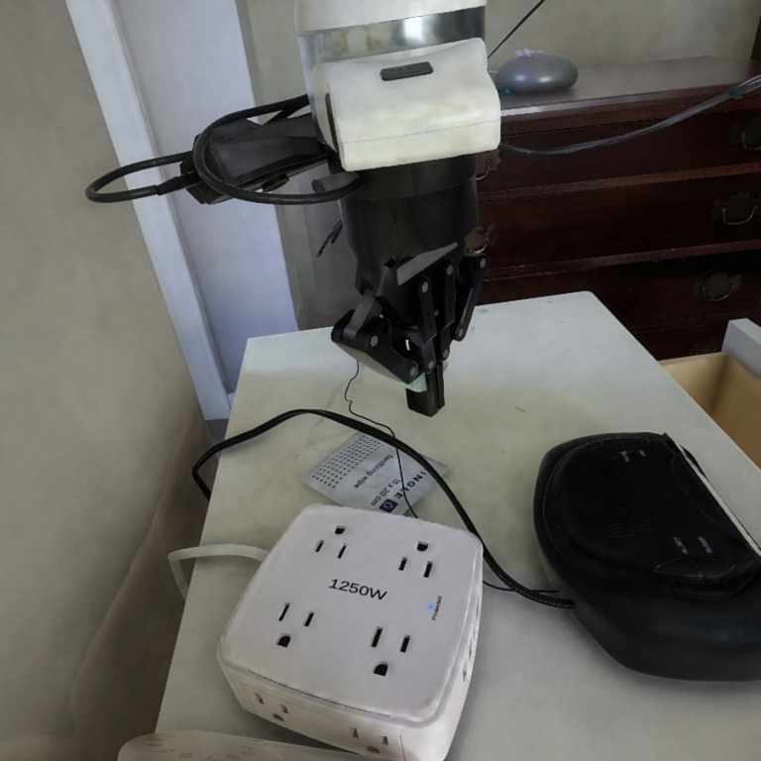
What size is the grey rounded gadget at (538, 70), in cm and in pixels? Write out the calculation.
Real size ~ 16.7 cm
Endpoints: (492, 73), (576, 68)
Apparent size = sqrt((576 - 492)**2 + (73 - 68)**2) = 84 px
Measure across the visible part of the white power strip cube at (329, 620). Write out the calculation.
Real size ~ 10.9 cm
Endpoints: (239, 598), (474, 657)
Apparent size = sqrt((474 - 239)**2 + (657 - 598)**2) = 242 px
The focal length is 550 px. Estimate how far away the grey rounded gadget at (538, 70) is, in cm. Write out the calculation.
Depth = focal length * real size / apparent size = 550 * 16.7 / 84 = 109.3 cm
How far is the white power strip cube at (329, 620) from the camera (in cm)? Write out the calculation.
Depth = focal length * real size / apparent size = 550 * 10.9 / 242 = 24.8 cm
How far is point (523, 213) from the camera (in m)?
1.093
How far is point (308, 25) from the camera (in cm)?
23.8
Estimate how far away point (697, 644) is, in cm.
22.6
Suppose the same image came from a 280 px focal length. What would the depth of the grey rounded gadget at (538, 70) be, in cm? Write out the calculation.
Depth = focal length * real size / apparent size = 280 * 16.7 / 84 = 55.7 cm
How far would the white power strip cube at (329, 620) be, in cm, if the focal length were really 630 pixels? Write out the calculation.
Depth = focal length * real size / apparent size = 630 * 10.9 / 242 = 28.4 cm
